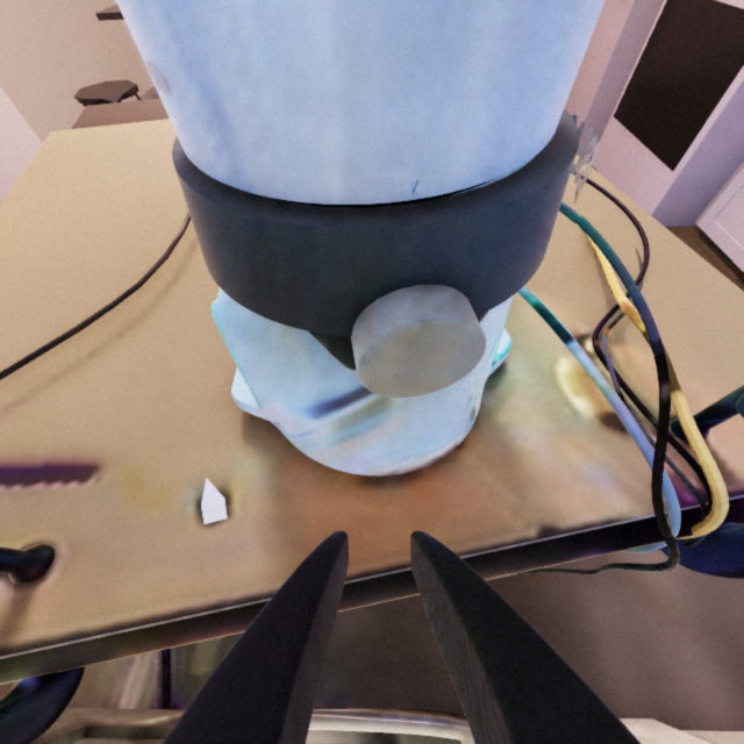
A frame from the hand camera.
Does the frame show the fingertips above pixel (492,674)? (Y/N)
Y.
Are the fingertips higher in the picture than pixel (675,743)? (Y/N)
Y.
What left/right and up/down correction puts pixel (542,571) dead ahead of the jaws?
I'd say 19.5 cm to the right and 19.2 cm down.
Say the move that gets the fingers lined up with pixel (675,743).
15.9 cm to the right and 14.3 cm down in the gripper's frame.
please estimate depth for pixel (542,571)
Maybe 38.6 cm.
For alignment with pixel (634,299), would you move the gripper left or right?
Going by the photo, right.
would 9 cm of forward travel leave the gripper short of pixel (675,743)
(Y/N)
N
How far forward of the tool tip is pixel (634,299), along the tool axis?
Pixel (634,299) is 3.5 cm ahead.
